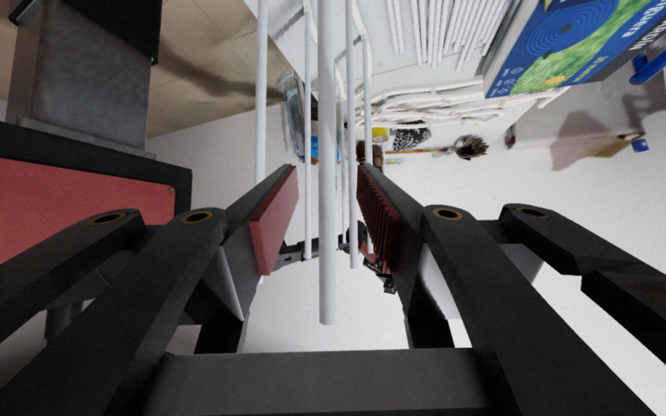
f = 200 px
<question>quick check: point column 4, row 147 or the white rod located at column 324, row 13 closer to cam?
A. the white rod located at column 324, row 13 B. point column 4, row 147</question>
<answer>A. the white rod located at column 324, row 13</answer>
<question>quick check: point column 182, row 197 or point column 543, row 8 closer to cam?
A. point column 182, row 197 B. point column 543, row 8</question>
<answer>B. point column 543, row 8</answer>
<question>quick check: point column 446, row 127 or point column 86, row 205 closer to cam?
A. point column 86, row 205 B. point column 446, row 127</question>
<answer>A. point column 86, row 205</answer>
<question>quick check: point column 62, row 53 or point column 259, row 176 closer to cam?
A. point column 62, row 53 B. point column 259, row 176</question>
<answer>B. point column 259, row 176</answer>
